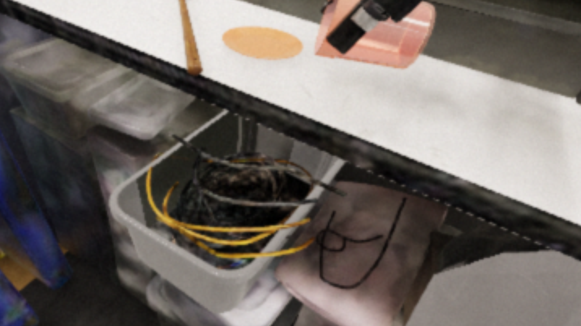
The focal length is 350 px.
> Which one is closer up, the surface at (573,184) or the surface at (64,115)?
the surface at (573,184)
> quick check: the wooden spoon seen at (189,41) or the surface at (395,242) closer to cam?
the wooden spoon seen at (189,41)
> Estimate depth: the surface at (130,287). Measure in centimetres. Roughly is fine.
around 100 cm
